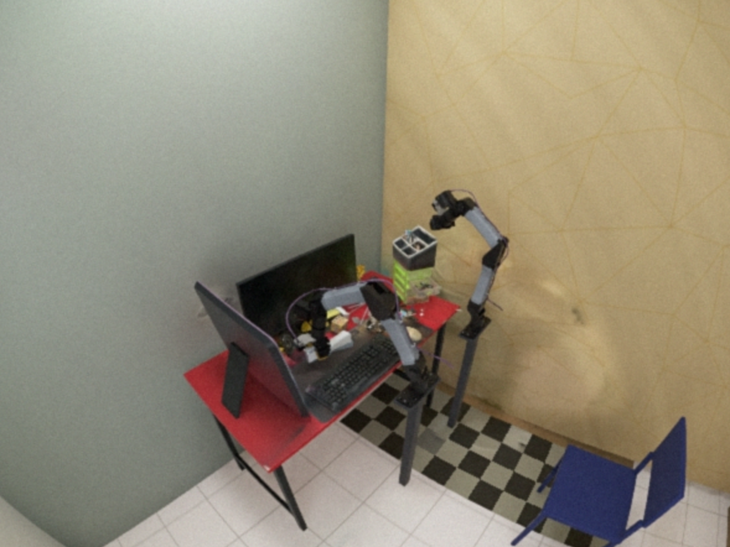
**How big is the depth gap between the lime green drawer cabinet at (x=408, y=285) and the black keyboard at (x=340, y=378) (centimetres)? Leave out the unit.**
45

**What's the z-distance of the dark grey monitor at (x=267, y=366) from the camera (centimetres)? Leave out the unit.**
100

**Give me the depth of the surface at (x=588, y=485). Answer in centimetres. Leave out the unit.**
106

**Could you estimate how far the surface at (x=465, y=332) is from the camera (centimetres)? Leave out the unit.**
153

